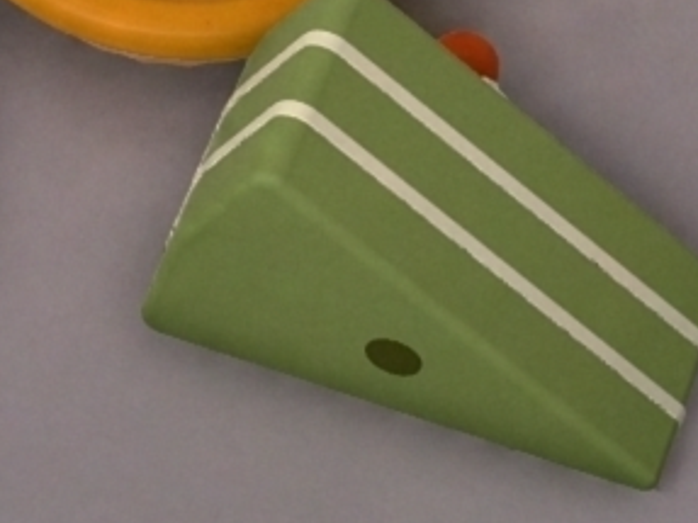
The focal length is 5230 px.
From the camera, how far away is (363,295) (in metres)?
0.601

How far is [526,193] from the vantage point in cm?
61.3

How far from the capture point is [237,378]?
0.619m

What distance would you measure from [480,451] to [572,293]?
0.022 metres

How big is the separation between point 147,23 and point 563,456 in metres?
0.071

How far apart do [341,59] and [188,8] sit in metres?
0.028

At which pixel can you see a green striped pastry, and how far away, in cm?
(373,239), 59.6 cm

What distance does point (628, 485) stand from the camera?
2.019 ft

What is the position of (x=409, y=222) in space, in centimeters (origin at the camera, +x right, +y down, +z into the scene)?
(0.7, -0.4, 60.0)

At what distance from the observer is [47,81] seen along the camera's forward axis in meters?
0.640

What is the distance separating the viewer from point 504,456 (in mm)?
617

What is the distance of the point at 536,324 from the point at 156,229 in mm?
51

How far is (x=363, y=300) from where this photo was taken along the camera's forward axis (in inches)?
23.71

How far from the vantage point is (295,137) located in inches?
23.34

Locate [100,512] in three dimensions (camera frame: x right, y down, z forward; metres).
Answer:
(-0.029, 0.029, 0.608)
